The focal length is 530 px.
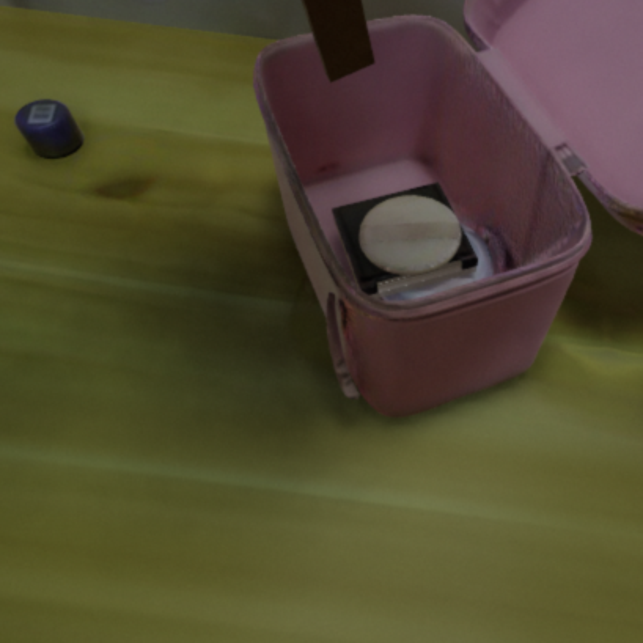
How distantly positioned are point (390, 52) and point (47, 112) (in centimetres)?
23.4

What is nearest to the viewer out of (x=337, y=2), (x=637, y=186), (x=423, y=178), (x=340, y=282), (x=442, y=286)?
(x=337, y=2)

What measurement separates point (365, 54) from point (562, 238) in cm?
14.0

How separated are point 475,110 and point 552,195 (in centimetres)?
8.2

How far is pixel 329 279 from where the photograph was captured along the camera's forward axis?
230 mm

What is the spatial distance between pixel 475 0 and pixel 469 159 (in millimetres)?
88

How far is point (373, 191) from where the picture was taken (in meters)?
0.360

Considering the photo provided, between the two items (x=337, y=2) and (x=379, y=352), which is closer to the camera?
(x=337, y=2)

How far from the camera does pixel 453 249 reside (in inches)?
11.13

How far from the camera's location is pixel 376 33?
0.309 m

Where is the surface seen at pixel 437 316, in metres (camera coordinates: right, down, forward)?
(0.048, -0.002, 0.206)

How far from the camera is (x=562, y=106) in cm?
28.1

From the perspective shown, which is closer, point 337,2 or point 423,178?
point 337,2

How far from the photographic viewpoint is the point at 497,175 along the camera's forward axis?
0.935 feet

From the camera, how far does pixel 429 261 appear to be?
0.279 m

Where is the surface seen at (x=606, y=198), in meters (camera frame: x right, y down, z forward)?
(0.130, -0.056, 0.228)

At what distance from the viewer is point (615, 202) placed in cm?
22.1
